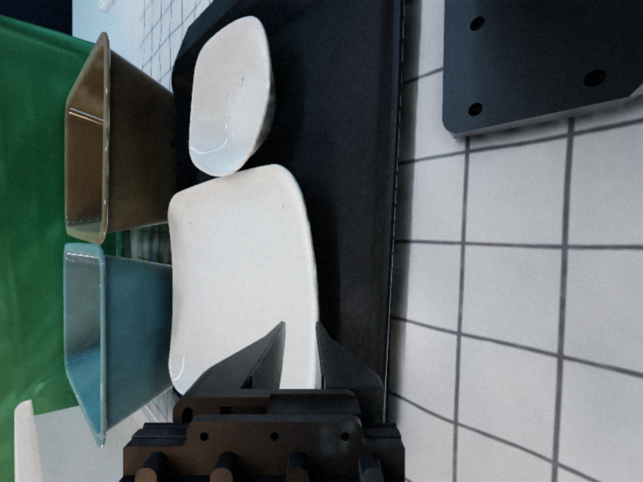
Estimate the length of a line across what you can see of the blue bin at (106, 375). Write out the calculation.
Physical size ≈ 18.8 cm
Opposite edges: (117, 256), (118, 423)
Size in pixels = √((118 − 117)² + (423 − 256)²) = 167 px
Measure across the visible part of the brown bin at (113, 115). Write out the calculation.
Physical size ≈ 19.2 cm
Opposite edges: (119, 54), (119, 230)
Size in pixels = 230 − 54 = 176 px
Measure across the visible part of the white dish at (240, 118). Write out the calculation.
Physical size ≈ 12.5 cm
Opposite edges: (228, 174), (240, 18)
Size in pixels = √((240 − 228)² + (174 − 18)²) = 156 px
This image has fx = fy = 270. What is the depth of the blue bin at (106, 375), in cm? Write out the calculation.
Distance from the camera = focal length × physical size / size in pixels = 270 × 18.8 / 167 = 30.4 cm
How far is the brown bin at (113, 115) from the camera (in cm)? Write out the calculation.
Distance from the camera = focal length × physical size / size in pixels = 270 × 19.2 / 176 = 29.5 cm
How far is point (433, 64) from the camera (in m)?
0.15
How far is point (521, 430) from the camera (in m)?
0.13
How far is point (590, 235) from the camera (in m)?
0.11
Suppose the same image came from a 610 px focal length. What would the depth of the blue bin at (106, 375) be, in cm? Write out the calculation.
Distance from the camera = focal length × physical size / size in pixels = 610 × 18.8 / 167 = 68.7 cm
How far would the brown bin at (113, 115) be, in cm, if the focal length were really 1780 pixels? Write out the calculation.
Distance from the camera = focal length × physical size / size in pixels = 1780 × 19.2 / 176 = 194.2 cm
